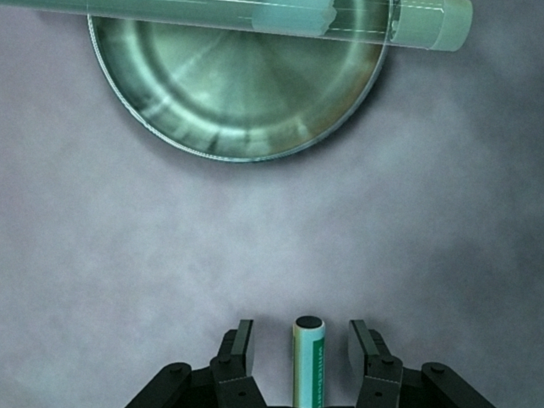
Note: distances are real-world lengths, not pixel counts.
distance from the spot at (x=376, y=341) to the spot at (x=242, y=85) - 14.0 cm
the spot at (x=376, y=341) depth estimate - 18.2 cm
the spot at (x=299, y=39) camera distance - 19.0 cm
